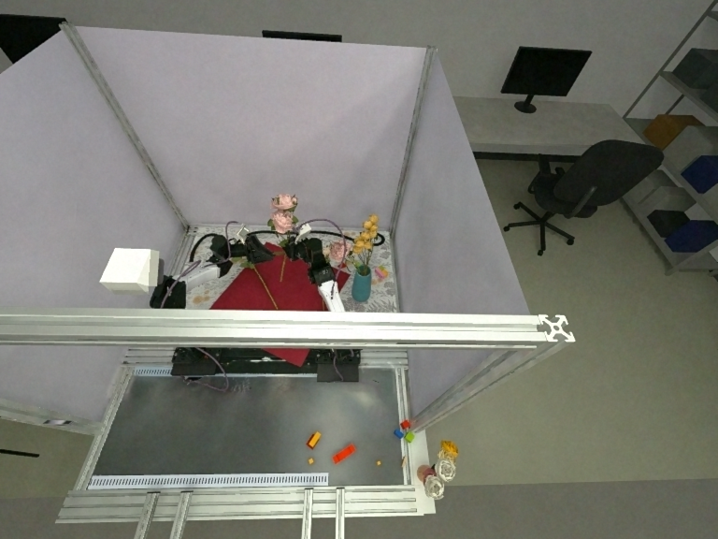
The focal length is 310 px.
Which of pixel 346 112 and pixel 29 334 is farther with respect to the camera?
pixel 346 112

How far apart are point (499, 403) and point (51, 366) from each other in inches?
89.87

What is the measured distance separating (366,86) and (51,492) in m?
2.583

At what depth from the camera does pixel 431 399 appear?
3.415 feet

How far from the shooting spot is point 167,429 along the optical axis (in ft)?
3.920

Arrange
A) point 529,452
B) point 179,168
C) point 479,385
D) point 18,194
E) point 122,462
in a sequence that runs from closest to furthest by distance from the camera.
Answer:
point 479,385
point 18,194
point 122,462
point 179,168
point 529,452

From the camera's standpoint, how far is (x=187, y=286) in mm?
1077

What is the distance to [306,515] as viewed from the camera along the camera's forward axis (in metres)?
1.056

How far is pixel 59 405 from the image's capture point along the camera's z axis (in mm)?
1046

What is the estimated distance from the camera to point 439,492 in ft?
2.953

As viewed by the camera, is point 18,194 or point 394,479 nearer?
point 18,194

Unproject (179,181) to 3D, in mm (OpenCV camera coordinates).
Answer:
(-900, -444, 1550)

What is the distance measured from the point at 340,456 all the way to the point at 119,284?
103.0 centimetres

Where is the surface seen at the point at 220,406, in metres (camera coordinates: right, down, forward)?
(-0.564, 0.556, 1.252)

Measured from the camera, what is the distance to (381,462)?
3.858ft

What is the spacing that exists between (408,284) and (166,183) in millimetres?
1310

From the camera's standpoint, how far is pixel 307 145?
139.8 centimetres
